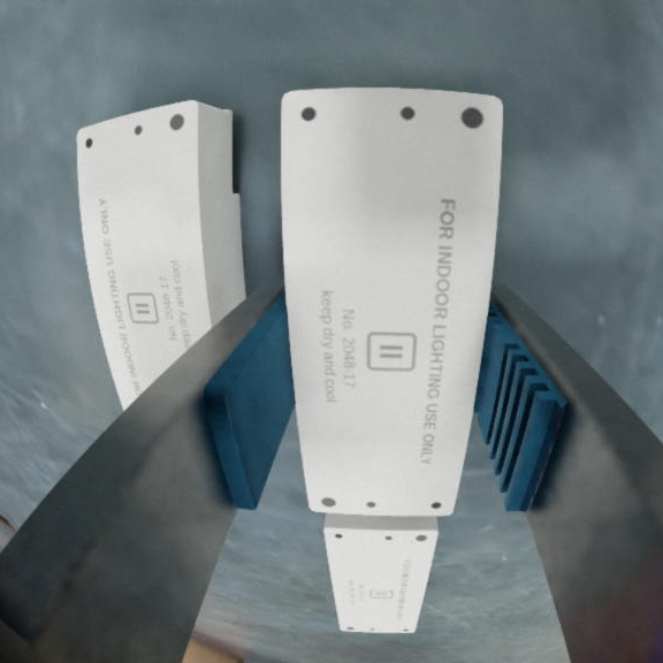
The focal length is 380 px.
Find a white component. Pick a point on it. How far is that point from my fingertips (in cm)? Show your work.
Where the fingertips would meet: pixel (386, 327), depth ≈ 8.7 cm
White component: pixel (381, 298), depth ≈ 6.7 cm
Ahead = object depth − fingertip depth = 6.7 − 8.7 = -2.0 cm
Right of the fingertips ≈ -0.1 cm
Down from the fingertips ≈ -0.5 cm
Total distance = √(ahead² + right² + down²) = √((-2.0)² + (-0.1)² + (-0.5)²) = 2.1 cm
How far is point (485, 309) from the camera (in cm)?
6.7
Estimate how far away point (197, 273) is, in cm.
7.7
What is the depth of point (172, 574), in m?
0.029
